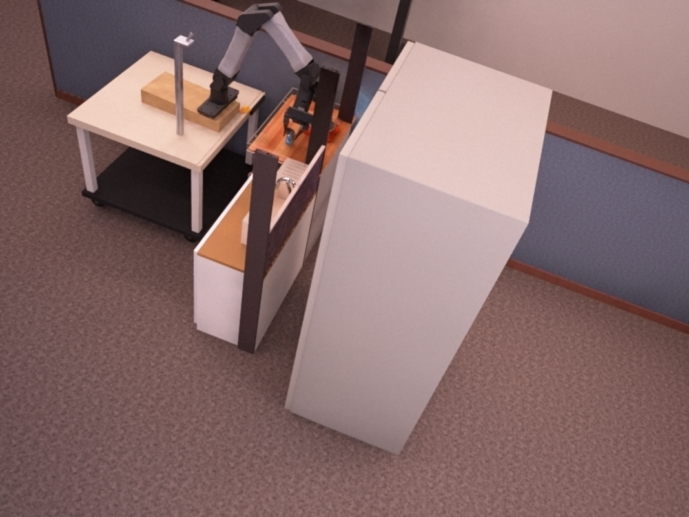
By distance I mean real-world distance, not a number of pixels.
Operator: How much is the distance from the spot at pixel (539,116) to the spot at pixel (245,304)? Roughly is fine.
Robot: 106 cm.
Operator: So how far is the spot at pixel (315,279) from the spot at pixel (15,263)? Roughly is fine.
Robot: 133 cm.
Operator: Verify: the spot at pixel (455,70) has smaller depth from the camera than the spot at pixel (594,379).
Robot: Yes.
